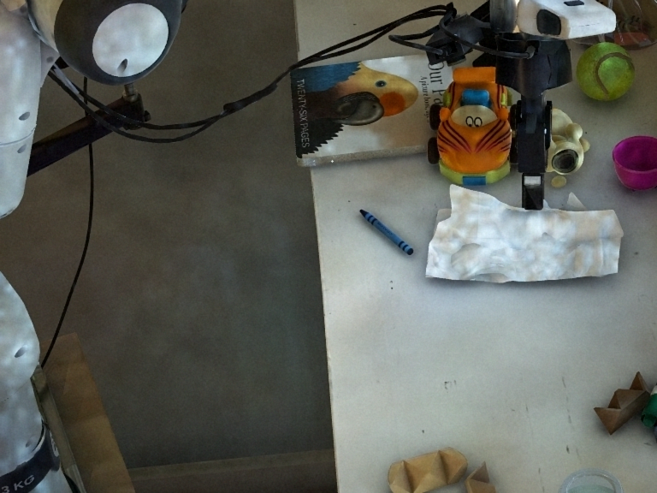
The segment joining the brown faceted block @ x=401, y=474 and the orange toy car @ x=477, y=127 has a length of 44 centimetres.
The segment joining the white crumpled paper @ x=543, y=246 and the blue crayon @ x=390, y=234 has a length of 16 centimetres.
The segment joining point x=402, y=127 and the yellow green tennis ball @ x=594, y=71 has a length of 22 centimetres.
